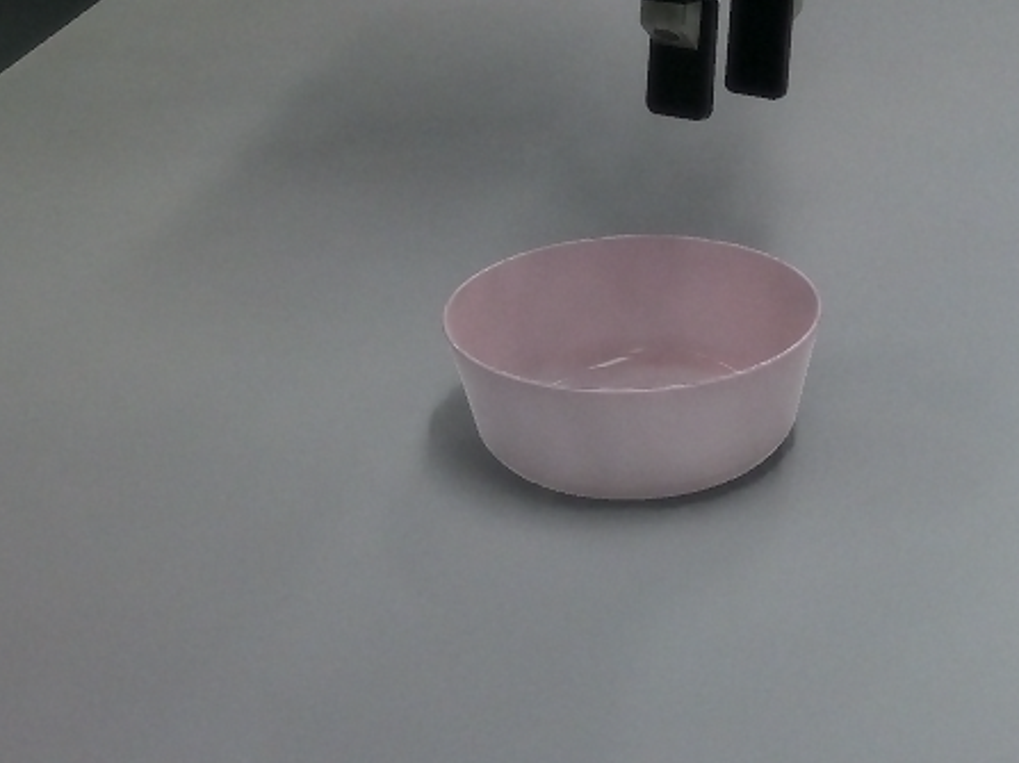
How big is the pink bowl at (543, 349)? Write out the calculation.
Actual size ≈ 10.6 cm
Edge pixels: (456, 366), (806, 366)
Apparent size = 806 − 456 = 350 px
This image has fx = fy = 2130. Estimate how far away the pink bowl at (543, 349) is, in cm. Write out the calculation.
Depth = focal length × actual size / apparent size = 2130 × 10.6 / 350 = 64.5 cm
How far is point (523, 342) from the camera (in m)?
0.708
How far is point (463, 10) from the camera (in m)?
1.137
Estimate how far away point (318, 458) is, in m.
0.674
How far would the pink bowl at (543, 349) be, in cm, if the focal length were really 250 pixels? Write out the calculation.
Depth = focal length × actual size / apparent size = 250 × 10.6 / 350 = 7.6 cm
